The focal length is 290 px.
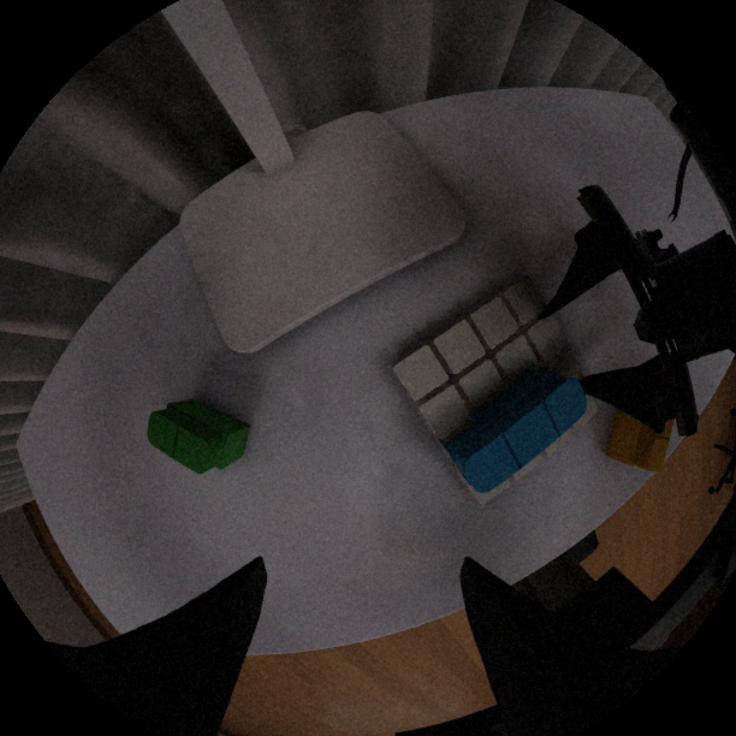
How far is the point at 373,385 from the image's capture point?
0.701ft

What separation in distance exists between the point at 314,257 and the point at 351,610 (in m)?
0.323

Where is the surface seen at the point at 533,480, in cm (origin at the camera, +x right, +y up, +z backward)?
(14.3, -9.6, -20.7)

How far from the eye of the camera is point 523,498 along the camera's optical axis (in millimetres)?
208

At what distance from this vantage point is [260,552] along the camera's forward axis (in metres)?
0.220

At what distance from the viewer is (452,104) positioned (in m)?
0.207

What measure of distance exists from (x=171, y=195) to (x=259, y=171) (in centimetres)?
10.9

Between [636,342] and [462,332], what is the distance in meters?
0.208

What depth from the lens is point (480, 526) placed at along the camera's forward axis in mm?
210

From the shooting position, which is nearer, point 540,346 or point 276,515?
point 540,346

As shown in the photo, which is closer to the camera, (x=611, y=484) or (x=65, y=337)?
(x=611, y=484)

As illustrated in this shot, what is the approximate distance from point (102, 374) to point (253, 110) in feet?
0.999

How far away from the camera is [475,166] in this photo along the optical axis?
208 mm

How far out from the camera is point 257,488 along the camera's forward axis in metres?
0.219

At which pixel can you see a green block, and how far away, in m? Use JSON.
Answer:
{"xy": [172, 434], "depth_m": 0.163}

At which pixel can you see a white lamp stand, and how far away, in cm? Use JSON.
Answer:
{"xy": [378, 190], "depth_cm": 19.4}

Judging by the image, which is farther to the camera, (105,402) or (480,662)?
(480,662)

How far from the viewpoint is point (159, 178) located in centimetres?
18.2

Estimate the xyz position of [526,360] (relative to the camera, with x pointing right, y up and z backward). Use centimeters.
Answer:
(11.3, 0.6, -18.4)

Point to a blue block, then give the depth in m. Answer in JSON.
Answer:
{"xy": [553, 410], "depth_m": 0.146}
